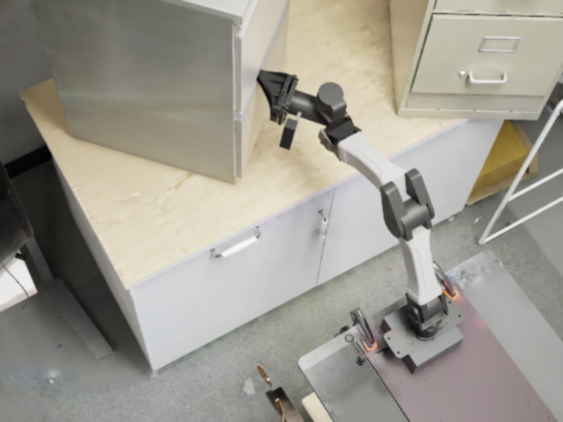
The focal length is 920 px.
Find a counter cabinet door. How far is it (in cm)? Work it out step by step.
Pixel: (232, 280)
Edge pixels: (141, 334), (322, 247)
Span in the image = √((322 − 141)² + (334 − 247)²) = 201 px
Actual span ≈ 60.1 cm
Depth = focal length × actual span / span in the image = 920 × 60.1 / 201 = 275.1 cm
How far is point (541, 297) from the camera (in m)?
3.216
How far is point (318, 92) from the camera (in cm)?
202.5
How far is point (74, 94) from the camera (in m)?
2.209
